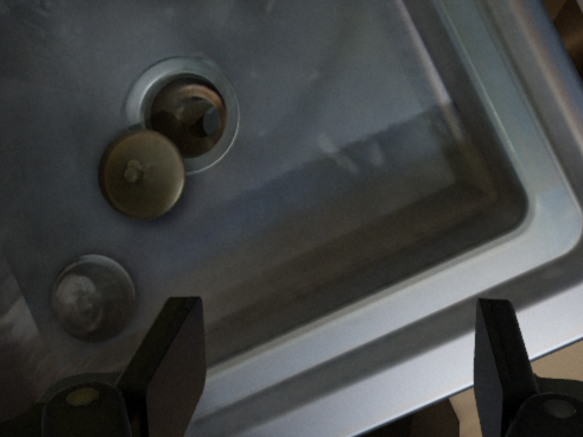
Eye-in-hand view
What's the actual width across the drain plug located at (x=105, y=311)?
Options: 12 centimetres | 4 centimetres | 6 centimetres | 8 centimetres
8 centimetres

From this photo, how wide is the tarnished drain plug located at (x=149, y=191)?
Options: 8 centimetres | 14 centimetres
8 centimetres

